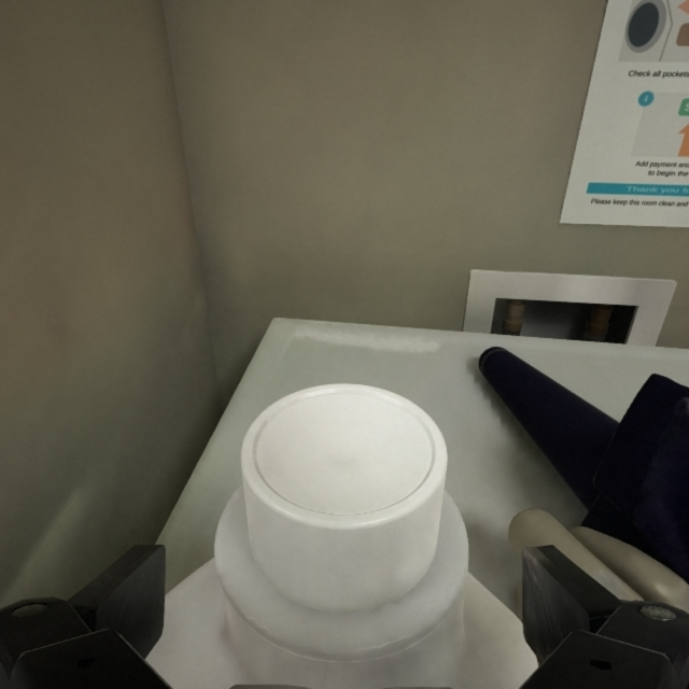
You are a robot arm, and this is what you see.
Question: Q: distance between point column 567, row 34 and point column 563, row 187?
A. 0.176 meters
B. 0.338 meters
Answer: A.

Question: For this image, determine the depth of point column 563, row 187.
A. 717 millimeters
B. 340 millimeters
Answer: A.

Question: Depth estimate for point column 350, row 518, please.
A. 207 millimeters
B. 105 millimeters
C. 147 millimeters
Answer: B.

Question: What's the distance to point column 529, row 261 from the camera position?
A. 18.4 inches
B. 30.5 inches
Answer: B.

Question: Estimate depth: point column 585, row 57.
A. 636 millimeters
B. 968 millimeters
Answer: A.

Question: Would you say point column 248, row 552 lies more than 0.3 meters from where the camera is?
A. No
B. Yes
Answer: A.

